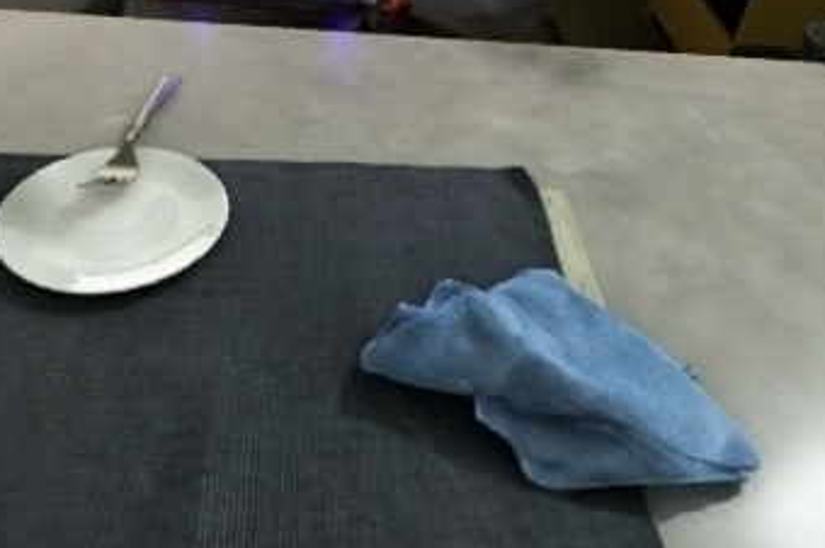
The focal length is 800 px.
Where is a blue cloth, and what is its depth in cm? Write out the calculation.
Pixel: (532, 326)
Opposite edges: (427, 299), (703, 482)
Size in the image = sqrt((703 - 427)^2 + (482 - 299)^2) = 331 px
Physical size ≈ 17.8 cm
Depth = focal length * physical size / size in the image = 800 * 17.8 / 331 = 43.0 cm
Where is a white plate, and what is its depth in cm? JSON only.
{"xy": [173, 229], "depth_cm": 50.4}
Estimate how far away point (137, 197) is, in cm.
52.4
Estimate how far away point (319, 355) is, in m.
0.446
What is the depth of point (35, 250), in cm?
47.6
